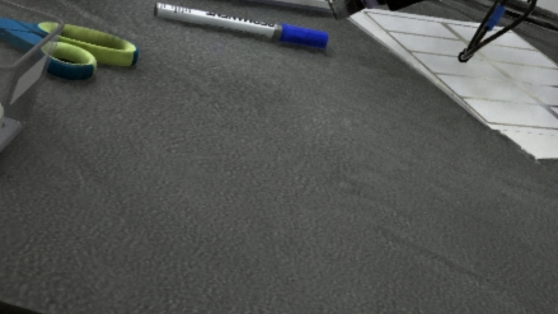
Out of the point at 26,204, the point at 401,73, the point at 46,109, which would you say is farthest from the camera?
the point at 401,73

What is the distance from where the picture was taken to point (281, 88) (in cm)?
91.1

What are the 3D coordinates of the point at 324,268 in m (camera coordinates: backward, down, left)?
(-0.667, 0.068, -0.028)

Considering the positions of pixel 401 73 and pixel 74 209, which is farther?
pixel 401 73

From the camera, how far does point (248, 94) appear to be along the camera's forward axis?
34.58 inches

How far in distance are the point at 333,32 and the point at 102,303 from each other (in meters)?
0.567

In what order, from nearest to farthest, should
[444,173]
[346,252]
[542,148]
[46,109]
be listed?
[346,252]
[46,109]
[444,173]
[542,148]

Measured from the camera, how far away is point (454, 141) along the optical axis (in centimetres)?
91.3

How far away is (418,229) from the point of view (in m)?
0.750

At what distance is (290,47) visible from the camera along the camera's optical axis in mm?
1009

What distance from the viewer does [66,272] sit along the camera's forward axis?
589 mm

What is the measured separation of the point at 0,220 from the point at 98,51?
0.253 m

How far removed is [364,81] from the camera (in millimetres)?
981

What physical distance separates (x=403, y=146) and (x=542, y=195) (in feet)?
0.382

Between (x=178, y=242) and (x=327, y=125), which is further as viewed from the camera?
(x=327, y=125)

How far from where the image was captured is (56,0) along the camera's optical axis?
0.943m

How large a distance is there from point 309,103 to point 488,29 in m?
0.274

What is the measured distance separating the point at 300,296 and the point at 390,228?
128mm

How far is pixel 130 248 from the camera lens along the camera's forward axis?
2.058 feet

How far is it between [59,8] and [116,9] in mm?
57

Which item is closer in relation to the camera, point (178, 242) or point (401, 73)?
point (178, 242)

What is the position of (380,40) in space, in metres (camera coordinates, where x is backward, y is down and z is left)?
(-1.095, -0.118, -0.103)

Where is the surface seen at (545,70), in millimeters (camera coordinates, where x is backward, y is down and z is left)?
(-1161, -93, -287)
